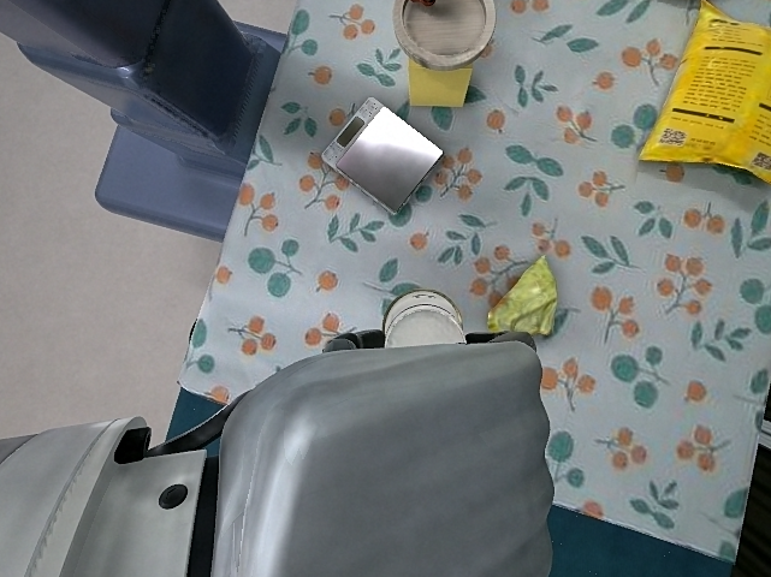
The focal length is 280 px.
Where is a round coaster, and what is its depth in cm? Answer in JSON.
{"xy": [469, 23], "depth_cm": 28.6}
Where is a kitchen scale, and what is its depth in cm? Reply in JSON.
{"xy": [367, 141], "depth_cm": 35.2}
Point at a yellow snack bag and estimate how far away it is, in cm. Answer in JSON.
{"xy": [754, 89], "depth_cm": 32.9}
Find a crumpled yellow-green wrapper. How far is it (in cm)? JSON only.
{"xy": [523, 315], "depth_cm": 32.8}
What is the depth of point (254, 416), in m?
0.066
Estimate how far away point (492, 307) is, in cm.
35.7
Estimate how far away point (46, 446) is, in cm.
5.2
